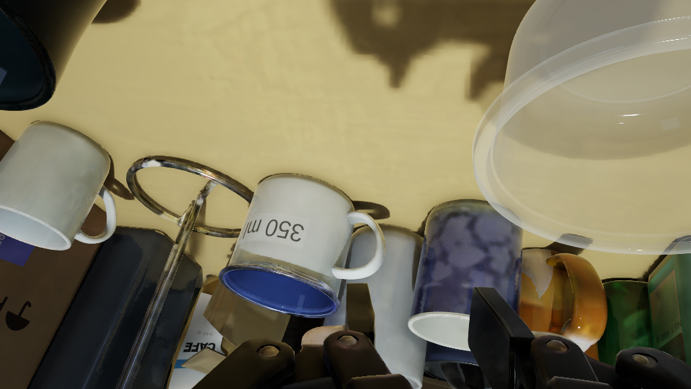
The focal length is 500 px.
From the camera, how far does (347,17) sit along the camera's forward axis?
259mm

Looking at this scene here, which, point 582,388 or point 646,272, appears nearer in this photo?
point 582,388

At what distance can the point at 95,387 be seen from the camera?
1.587 ft

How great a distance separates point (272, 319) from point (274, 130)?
228 mm

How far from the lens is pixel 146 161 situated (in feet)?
1.396

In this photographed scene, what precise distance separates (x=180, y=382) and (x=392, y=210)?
35.9 centimetres

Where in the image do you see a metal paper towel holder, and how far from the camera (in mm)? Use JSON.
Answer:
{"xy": [137, 356], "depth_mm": 388}

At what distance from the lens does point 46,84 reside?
8.07 inches

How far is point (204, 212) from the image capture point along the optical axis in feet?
1.667

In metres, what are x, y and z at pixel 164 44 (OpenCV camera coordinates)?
(-0.111, -0.092, 0.307)

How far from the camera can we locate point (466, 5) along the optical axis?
9.37 inches

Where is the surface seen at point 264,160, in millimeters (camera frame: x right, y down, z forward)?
(-65, -27, 397)

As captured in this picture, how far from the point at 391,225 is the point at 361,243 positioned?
0.101 ft

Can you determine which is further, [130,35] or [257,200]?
[257,200]

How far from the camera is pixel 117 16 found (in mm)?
295

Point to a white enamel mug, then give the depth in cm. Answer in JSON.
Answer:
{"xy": [287, 256], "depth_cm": 36.5}

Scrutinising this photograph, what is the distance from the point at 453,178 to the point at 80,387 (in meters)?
0.403

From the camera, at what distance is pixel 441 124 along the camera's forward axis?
1.032ft

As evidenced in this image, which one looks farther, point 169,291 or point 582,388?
point 169,291
